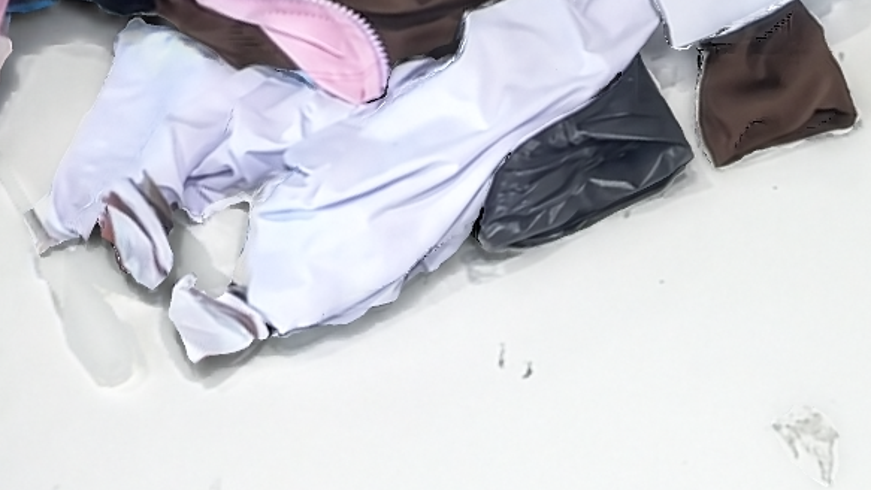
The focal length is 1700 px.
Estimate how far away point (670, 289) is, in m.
0.77
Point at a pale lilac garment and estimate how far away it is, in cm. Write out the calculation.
Pixel: (372, 166)
Opposite edges: (27, 227), (621, 70)
Apparent size = sqrt((621 - 27)^2 + (227 - 70)^2) = 614 px
True size ≈ 29.5 cm
Distance from the camera = focal length * true size / apparent size = 1700 * 29.5 / 614 = 81.7 cm
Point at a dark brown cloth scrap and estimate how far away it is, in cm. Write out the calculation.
Pixel: (788, 53)
Opposite edges: (692, 117), (835, 55)
Apparent size = sqrt((835 - 692)^2 + (117 - 55)^2) = 156 px
True size ≈ 7.7 cm
Distance from the camera = focal length * true size / apparent size = 1700 * 7.7 / 156 = 83.9 cm
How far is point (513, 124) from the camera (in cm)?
76.5
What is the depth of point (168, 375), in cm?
75.8
